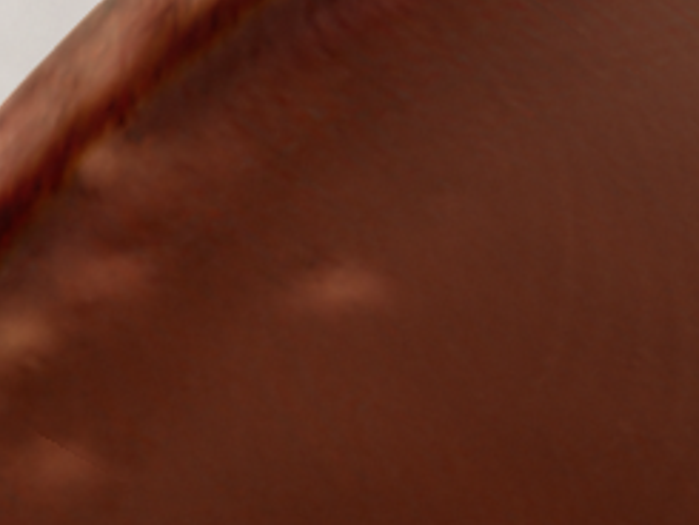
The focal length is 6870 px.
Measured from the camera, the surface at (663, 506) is 15.7 in away.
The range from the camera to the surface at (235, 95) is 15.0 in.
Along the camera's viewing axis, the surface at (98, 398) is 15.6 in out.
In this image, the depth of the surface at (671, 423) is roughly 15.5 in.
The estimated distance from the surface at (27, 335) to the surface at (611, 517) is 1.4 in.
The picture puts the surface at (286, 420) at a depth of 15.6 in.
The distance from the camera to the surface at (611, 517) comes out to 15.7 in.
